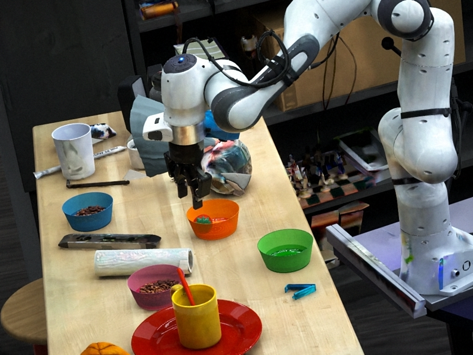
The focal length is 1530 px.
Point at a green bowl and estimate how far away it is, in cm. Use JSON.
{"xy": [289, 258], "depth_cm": 318.3}
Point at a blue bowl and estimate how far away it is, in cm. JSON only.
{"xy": [76, 203], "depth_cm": 357.1}
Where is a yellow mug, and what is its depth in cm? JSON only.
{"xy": [191, 329], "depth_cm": 295.1}
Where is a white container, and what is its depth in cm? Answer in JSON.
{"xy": [75, 134], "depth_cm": 379.7}
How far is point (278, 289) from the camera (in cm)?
315.7
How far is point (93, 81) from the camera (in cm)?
433.3
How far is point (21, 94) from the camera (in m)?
4.290
